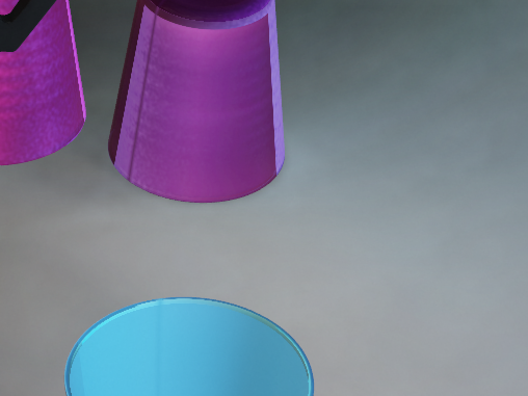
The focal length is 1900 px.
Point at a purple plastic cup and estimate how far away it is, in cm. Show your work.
Position in the image: (180, 96)
Edge pixels: (116, 101), (281, 101)
Span in the image = 281 − 116 = 165 px
Real span ≈ 6.8 cm
Distance = focal length × real span ÷ span in the image = 1900 × 6.8 ÷ 165 = 78.3 cm
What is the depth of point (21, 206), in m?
0.766
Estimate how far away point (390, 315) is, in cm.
73.5
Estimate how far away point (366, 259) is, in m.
0.761
